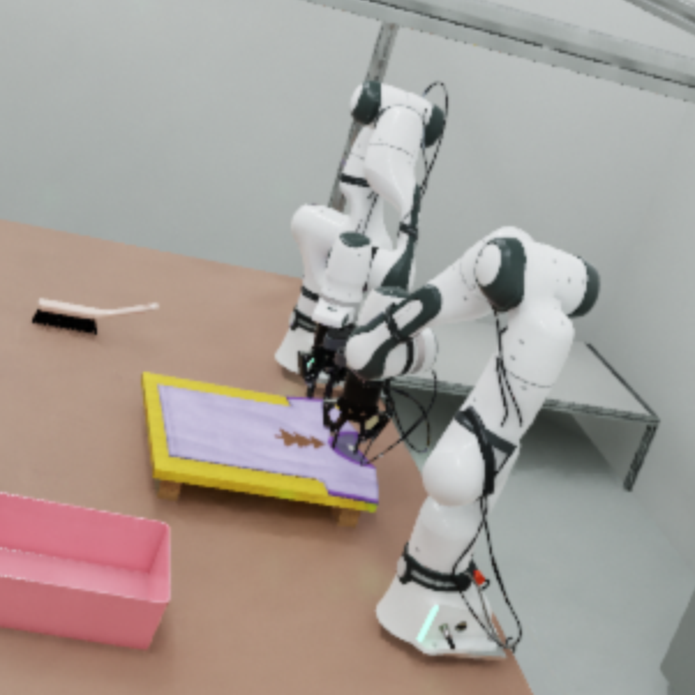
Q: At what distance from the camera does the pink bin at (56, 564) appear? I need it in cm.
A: Roughly 230 centimetres.
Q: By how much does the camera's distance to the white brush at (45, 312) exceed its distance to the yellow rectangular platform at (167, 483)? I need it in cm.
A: Roughly 57 centimetres.
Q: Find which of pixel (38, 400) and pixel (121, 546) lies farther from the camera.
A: Pixel (38, 400).
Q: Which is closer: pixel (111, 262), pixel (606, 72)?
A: Pixel (606, 72).
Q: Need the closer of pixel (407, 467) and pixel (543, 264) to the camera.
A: Pixel (543, 264).
